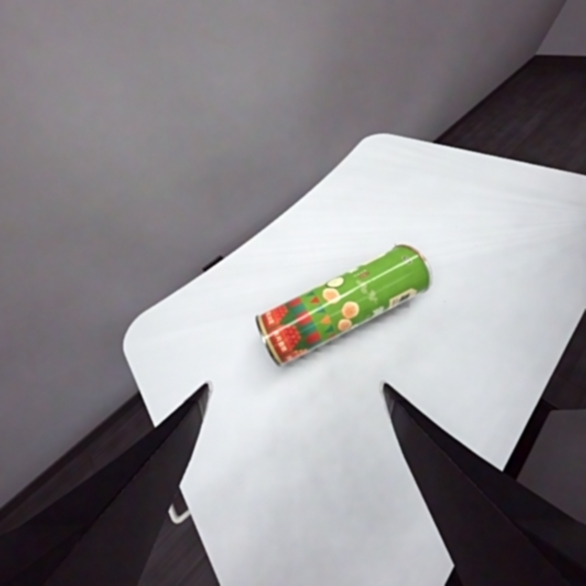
how far is it the point at 101,231 to the point at 85,443
I need it in m. Digits only. 0.983
In this picture, how far from the camera is the point at 207,108? I need it in m. Digits only. 0.474
Can you tell how far the point at 85,443 is from the camera? I need it in m. Digits only. 0.850
So how far away from us is the point at 480,167 in this picture? I need it in m. Digits only. 0.369
I need to know: is the point at 189,357 nearer the camera than the point at 101,231 is? Reply YES or NO. YES.
Of the point at 449,305 and the point at 412,266, which lies nearer to the camera? point at 412,266
Estimate the real-world distance between the point at 412,266 and the point at 480,167. I need it in m. Digits only. 0.335
